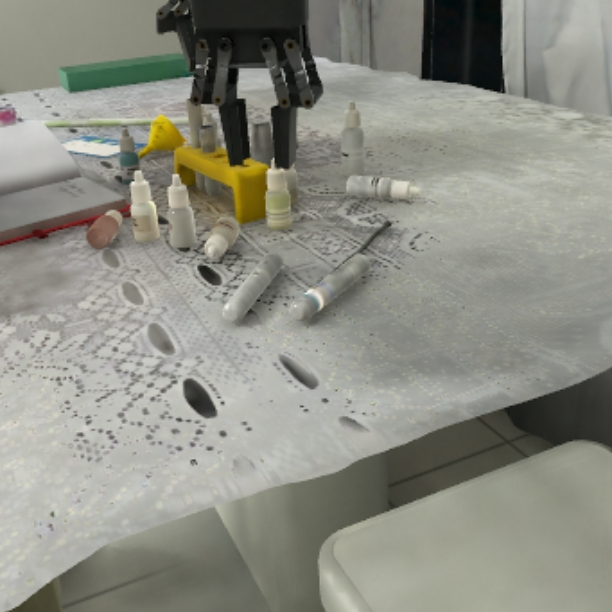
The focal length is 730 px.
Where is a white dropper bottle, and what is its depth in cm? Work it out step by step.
Position in the image: (363, 182)
Endpoints: (346, 185), (390, 189)
Size in the image = sqrt((390 - 346)^2 + (189 - 185)^2) = 44 px
Real size ≈ 4.7 cm
Depth = focal length * real size / size in the image = 730 * 4.7 / 44 = 78.0 cm
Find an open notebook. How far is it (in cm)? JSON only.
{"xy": [26, 198], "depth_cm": 81.5}
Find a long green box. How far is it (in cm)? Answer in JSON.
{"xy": [112, 76], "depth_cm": 157.1}
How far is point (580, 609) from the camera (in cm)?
63.9
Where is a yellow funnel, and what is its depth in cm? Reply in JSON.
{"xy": [162, 137], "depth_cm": 98.1}
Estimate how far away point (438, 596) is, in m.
0.662
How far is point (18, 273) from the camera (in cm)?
64.9
